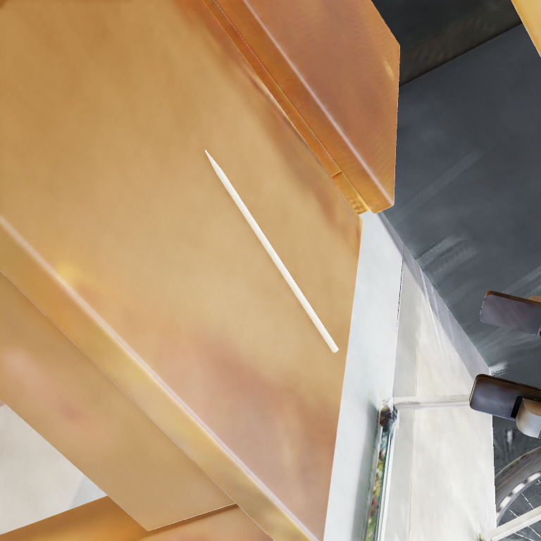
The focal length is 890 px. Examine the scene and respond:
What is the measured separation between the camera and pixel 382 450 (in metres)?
1.588

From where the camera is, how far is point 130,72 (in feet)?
1.572

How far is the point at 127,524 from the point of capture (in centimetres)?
50.0

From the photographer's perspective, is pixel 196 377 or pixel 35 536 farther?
pixel 35 536

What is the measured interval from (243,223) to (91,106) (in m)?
0.124

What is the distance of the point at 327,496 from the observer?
19.14 inches

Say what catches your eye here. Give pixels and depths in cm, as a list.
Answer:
- thin wooden skewer (237, 201): 52.1 cm

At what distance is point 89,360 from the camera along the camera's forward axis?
1.324 ft

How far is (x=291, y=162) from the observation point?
614 millimetres

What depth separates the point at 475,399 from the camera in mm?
493

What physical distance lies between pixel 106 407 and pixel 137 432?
21 mm

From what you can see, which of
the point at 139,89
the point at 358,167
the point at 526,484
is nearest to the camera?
the point at 139,89

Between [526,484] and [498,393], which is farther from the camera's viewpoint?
[526,484]

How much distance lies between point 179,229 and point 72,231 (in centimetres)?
8.4

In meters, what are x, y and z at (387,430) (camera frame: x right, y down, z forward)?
(0.214, 0.292, 1.624)

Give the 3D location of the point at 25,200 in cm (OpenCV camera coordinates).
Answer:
(-10.2, -2.9, 36.9)

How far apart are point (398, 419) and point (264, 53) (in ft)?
3.646

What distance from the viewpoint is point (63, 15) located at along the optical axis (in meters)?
0.445
